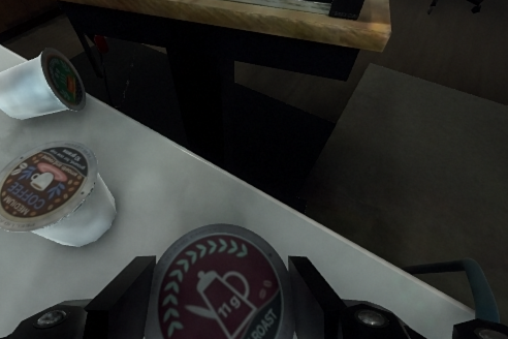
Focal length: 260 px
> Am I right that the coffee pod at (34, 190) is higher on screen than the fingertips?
Yes.
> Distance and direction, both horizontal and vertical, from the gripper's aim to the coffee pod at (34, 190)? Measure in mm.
89mm to the left / 31mm up.
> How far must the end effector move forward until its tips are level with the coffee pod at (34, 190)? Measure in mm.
25mm.
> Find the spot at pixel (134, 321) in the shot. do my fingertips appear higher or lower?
Higher.
